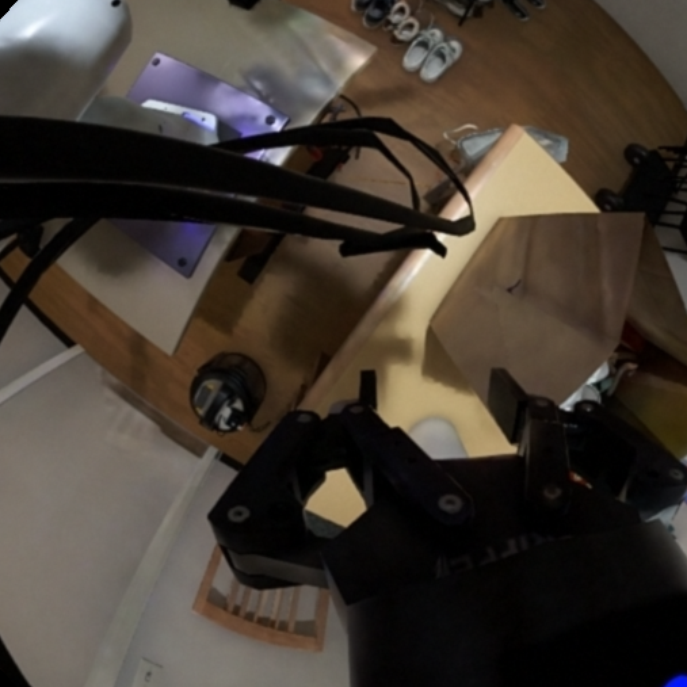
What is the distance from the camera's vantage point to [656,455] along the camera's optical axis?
0.233ft

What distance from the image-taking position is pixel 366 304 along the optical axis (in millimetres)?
1346

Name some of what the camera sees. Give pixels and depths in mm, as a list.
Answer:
- black round appliance [229, 390]: 1211 mm
- wooden chair [202, 606]: 810 mm
- fleece-lined shoe [401, 39]: 918 mm

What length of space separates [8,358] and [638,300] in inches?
80.23

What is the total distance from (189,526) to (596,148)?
236.2 centimetres

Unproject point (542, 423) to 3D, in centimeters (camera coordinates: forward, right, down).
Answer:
(9.4, 6.3, 2.6)

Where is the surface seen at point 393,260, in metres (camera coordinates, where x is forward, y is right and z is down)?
(1.286, 0.190, -0.319)

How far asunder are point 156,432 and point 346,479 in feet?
3.82

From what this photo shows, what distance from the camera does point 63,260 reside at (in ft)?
1.73

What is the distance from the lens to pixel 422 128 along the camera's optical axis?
1108mm

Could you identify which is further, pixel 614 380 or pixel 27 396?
pixel 27 396

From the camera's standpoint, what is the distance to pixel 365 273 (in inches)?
51.43

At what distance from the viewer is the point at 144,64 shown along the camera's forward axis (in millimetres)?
405

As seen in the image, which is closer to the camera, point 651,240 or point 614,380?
point 651,240

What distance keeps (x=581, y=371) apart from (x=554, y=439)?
172mm

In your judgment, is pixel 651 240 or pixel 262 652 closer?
pixel 651 240

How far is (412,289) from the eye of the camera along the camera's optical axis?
0.56 meters

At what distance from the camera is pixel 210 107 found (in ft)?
1.40
